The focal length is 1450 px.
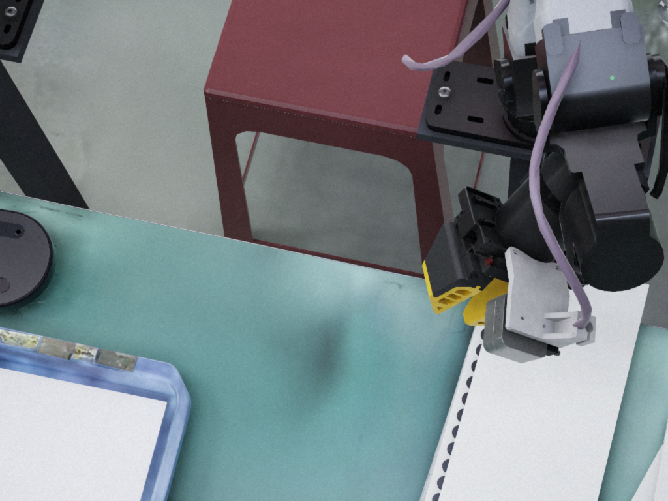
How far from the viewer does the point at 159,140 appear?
2.180 metres

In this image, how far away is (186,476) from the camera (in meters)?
1.214

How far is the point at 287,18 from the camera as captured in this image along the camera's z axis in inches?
67.11

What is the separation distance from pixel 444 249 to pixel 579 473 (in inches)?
8.95

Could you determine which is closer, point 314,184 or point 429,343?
point 429,343

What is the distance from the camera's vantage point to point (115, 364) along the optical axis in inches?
48.06

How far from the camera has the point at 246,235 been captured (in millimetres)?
2012

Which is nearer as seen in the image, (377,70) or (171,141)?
(377,70)

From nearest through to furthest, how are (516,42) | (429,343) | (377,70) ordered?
1. (516,42)
2. (429,343)
3. (377,70)

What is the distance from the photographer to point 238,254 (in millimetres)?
1285

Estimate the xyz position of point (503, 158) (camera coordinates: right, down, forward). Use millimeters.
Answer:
(248, -134, 2121)

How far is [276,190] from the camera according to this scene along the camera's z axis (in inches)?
83.99

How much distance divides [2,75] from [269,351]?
51.2 centimetres

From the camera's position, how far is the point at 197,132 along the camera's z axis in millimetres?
2180

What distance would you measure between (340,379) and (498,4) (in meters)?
0.340

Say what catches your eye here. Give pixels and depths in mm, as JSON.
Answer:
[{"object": "blue tray", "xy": [139, 379], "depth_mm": 1224}]

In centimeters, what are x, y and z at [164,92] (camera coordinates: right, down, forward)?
(-25.9, -24.1, 221.0)

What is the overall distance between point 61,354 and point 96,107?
3.407 ft
